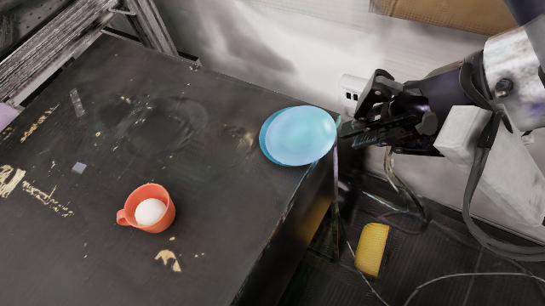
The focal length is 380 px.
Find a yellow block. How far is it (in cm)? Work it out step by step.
Location: (370, 257)
Opposite edges: (366, 274), (378, 223)
Apparent size = sqrt((378 - 366)**2 + (274 - 223)**2) = 52 px
Real size ~ 15.4 cm
Depth = focal length * real size / apparent size = 380 * 15.4 / 52 = 112.5 cm
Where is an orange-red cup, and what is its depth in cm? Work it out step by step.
Location: (140, 195)
Opposite edges: (126, 200), (175, 213)
Apparent size = sqrt((175 - 126)**2 + (213 - 200)**2) = 51 px
Real size ~ 6.3 cm
Depth = focal length * real size / apparent size = 380 * 6.3 / 51 = 46.9 cm
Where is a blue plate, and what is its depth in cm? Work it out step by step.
Location: (286, 145)
Opposite edges: (268, 151), (332, 119)
Apparent size = sqrt((332 - 268)**2 + (151 - 119)**2) = 72 px
Real size ~ 9.9 cm
Depth = focal length * real size / apparent size = 380 * 9.9 / 72 = 52.2 cm
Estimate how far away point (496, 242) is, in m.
0.22
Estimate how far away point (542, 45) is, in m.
0.20
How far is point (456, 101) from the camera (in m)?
0.33
